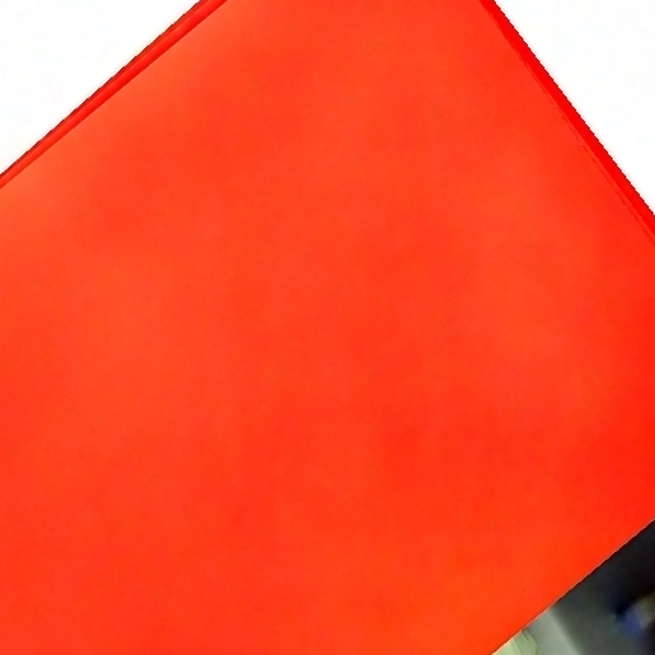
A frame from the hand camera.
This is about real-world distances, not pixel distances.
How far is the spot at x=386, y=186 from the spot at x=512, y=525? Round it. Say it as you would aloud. Twelve centimetres
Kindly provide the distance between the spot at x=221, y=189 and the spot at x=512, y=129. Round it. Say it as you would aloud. Ten centimetres
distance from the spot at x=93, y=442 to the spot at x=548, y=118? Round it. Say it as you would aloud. Eighteen centimetres
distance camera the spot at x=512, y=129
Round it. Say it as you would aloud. Nineteen centimetres
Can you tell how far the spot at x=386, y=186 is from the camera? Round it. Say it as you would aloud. Nineteen centimetres
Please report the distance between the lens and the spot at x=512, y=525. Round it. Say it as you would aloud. Twenty centimetres
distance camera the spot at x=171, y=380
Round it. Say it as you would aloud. Nineteen centimetres
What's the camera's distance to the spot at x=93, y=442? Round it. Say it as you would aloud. Nineteen centimetres
